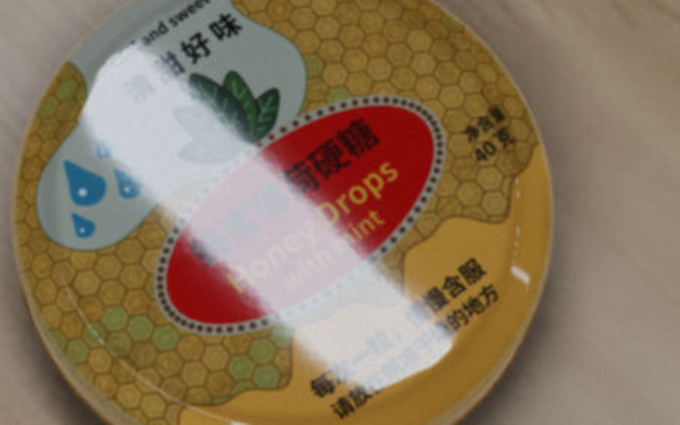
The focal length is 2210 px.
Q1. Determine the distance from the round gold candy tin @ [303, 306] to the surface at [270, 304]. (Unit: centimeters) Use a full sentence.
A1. A string stretched from the round gold candy tin @ [303, 306] to the surface at [270, 304] would measure 0.4 centimetres.

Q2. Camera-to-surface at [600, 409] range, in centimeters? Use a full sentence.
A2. The camera sees the surface at [600, 409] at a depth of 30.3 centimetres.

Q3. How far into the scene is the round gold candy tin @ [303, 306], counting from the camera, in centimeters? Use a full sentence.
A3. Along the camera's viewing axis, the round gold candy tin @ [303, 306] is 28.4 centimetres out.

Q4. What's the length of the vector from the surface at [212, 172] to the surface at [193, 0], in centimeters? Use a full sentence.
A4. The distance of the surface at [212, 172] from the surface at [193, 0] is about 2.5 centimetres.

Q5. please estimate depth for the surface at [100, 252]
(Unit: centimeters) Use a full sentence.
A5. Along the camera's viewing axis, the surface at [100, 252] is 28.5 centimetres out.

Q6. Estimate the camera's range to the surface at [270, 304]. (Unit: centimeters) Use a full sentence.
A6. The z-distance from the camera to the surface at [270, 304] is 28.4 centimetres.

